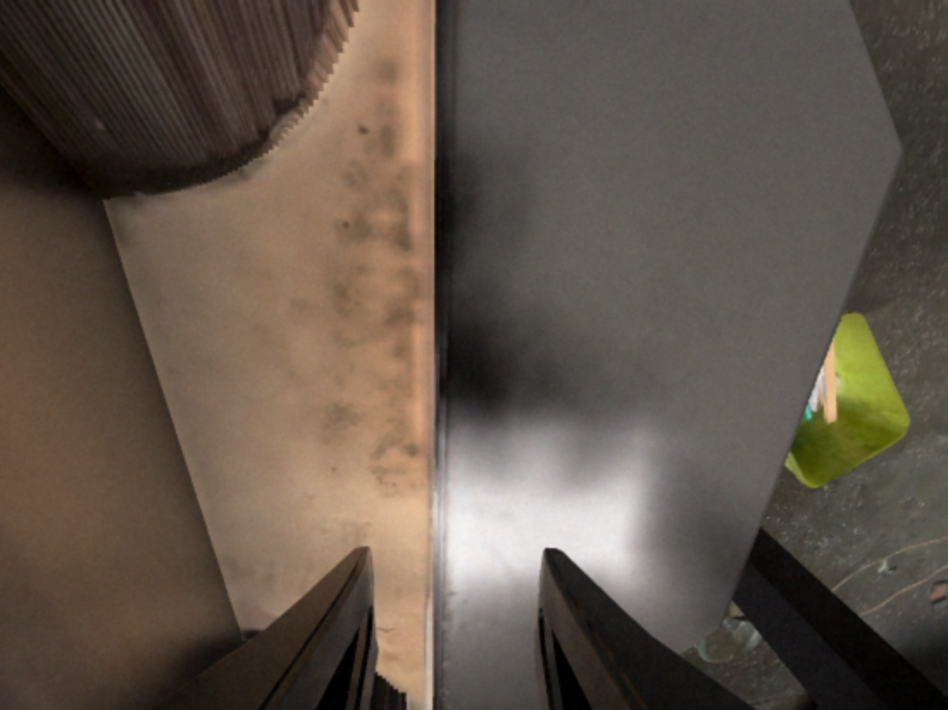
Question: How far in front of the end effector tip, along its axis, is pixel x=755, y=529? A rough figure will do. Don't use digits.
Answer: three centimetres

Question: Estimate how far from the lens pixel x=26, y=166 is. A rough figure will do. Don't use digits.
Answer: seven centimetres

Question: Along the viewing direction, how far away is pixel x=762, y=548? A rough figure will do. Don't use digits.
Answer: thirty-six centimetres

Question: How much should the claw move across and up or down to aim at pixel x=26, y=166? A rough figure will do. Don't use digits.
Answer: left: six centimetres, up: eight centimetres

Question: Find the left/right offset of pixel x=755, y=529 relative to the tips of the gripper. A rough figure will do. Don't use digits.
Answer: right: nine centimetres

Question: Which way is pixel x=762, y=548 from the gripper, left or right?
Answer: right

